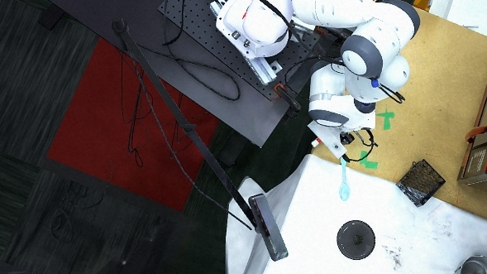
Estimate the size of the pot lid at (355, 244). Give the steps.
Physical span ~ 12.2 cm
Opposite edges: (355, 220), (355, 259)
Apparent span = 259 - 220 = 39 px
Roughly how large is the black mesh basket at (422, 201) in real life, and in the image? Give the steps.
Physical span ~ 12.2 cm
Opposite edges: (406, 196), (433, 169)
Apparent span = sqrt((433 - 406)**2 + (196 - 169)**2) = 38 px
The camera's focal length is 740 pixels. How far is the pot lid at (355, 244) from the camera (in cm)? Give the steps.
Depth = focal length * physical span / apparent span = 740 * 12.2 / 39 = 231.5 cm
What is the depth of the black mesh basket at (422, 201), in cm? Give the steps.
Depth = focal length * physical span / apparent span = 740 * 12.2 / 38 = 237.6 cm
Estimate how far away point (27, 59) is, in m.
3.133
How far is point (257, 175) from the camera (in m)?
3.095
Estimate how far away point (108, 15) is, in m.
2.311
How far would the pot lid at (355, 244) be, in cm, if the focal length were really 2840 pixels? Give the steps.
Depth = focal length * physical span / apparent span = 2840 * 12.2 / 39 = 888.4 cm
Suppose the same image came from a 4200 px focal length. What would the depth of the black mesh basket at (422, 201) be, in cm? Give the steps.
Depth = focal length * physical span / apparent span = 4200 * 12.2 / 38 = 1348.4 cm
